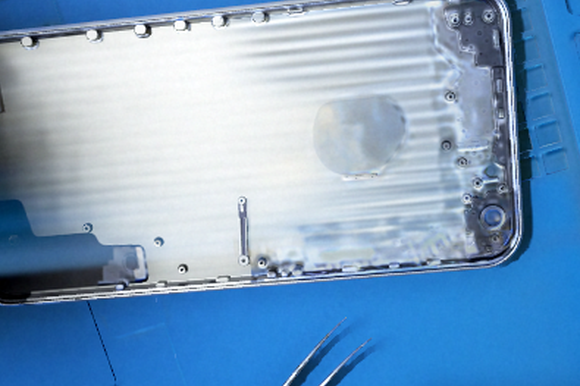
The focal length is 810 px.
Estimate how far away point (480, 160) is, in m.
0.222
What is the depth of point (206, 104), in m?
0.225
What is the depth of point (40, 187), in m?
0.232
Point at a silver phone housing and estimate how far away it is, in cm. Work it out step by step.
Pixel: (171, 104)
Edges: (219, 7), (247, 287)
Size in pixels = sqrt((247 - 219)**2 + (287 - 7)**2) = 281 px
Real size ~ 7.8 cm
Distance from the camera = focal length * real size / size in pixels = 810 * 7.8 / 281 = 22.5 cm
